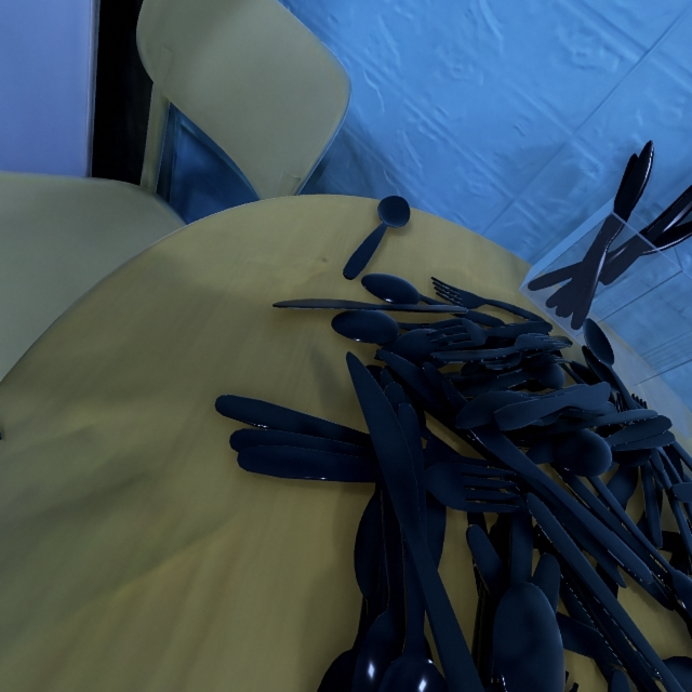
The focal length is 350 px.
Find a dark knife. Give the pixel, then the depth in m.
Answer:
(665, 436), 0.270 m

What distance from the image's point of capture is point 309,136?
418 mm

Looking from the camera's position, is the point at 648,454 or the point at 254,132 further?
the point at 254,132

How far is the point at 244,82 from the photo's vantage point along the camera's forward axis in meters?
0.48

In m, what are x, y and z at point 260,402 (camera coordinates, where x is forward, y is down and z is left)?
(0.167, 0.027, 0.041)

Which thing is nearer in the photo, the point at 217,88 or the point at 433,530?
the point at 433,530

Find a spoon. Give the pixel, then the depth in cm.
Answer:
(568, 448), 22.1 cm

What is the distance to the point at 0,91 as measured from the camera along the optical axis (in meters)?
0.61

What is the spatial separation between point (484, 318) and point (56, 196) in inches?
24.66

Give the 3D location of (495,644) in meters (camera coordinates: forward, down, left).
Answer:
(0.125, 0.107, -0.054)

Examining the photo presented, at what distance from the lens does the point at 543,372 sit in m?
0.27

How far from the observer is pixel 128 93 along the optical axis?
0.78 m

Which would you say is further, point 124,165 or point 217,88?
point 124,165

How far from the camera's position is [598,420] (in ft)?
0.81

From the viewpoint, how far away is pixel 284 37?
0.44 meters

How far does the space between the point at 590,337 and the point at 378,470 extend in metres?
0.28

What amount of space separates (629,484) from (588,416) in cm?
6.0

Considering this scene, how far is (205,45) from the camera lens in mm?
476

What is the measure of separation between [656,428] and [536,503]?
16.4 cm
